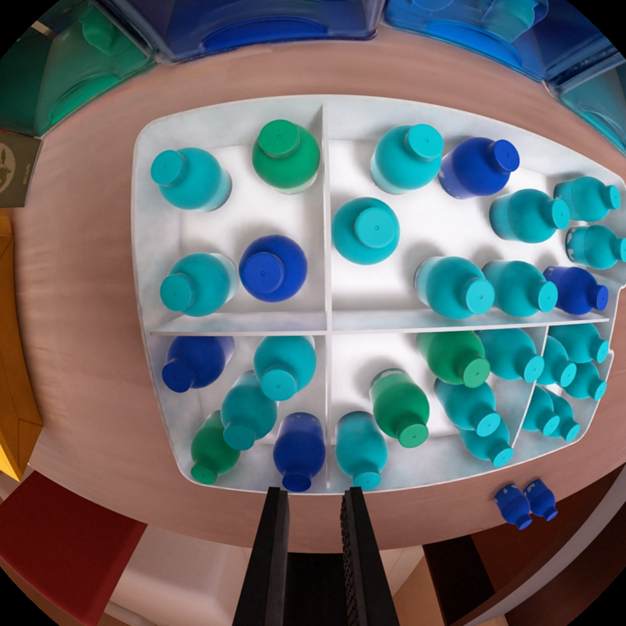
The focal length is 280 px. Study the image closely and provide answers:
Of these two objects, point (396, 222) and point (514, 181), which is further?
point (514, 181)

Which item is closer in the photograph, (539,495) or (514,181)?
(514,181)

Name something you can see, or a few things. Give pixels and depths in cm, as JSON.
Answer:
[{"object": "small green container", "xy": [281, 148], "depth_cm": 7.3}, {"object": "small blue cylinder", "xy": [295, 454], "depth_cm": 11.0}, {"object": "small teal cylinder", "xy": [401, 160], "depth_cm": 8.1}, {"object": "teal container", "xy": [185, 172], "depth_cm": 7.9}]

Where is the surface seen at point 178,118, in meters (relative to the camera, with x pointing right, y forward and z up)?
(-0.050, 0.077, 0.073)

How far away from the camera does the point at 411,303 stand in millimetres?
125

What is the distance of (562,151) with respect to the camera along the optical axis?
0.246ft

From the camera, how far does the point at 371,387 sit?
0.429 ft

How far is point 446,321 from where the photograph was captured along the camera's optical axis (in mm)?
105

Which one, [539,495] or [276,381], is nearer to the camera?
[276,381]

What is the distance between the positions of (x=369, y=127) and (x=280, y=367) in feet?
0.330

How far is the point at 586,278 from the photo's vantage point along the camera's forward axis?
8.8 cm

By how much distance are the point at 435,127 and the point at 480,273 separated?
0.204 ft

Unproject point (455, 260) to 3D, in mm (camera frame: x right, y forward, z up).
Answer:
(54, 94, 20)

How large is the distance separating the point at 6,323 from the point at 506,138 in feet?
1.087

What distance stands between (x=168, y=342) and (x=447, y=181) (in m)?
0.143

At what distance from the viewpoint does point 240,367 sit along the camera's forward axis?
0.442 ft

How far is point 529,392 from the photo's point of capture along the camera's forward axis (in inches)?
4.13

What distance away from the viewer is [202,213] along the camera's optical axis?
0.384 ft
